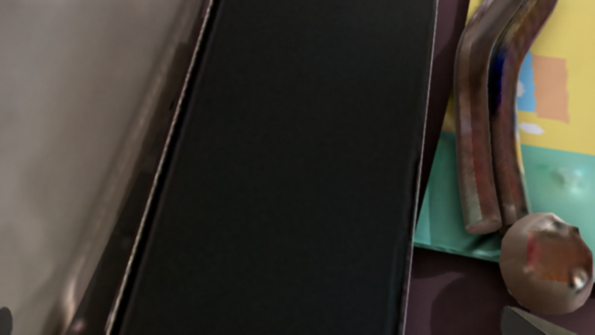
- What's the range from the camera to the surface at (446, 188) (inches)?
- about 7.1 inches
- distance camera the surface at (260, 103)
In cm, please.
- about 18.4 centimeters
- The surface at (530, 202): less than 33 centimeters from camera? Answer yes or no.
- yes
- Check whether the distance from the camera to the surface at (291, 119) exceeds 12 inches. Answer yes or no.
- no
